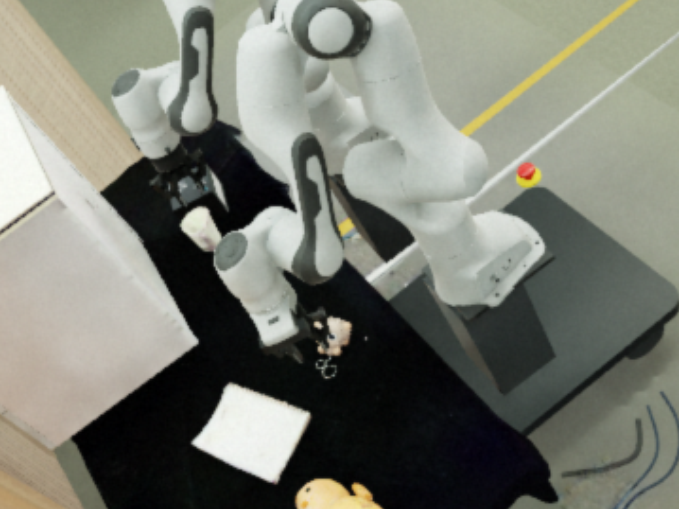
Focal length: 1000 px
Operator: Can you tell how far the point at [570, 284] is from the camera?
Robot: 2.54 m.
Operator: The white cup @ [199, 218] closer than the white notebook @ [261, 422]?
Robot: Nope.
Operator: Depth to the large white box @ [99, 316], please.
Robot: 1.91 m.
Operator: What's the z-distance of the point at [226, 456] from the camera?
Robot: 1.94 m.
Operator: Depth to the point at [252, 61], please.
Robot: 1.54 m.
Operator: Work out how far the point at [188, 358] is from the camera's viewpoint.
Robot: 2.11 m.
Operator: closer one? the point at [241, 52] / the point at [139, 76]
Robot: The point at [241, 52].
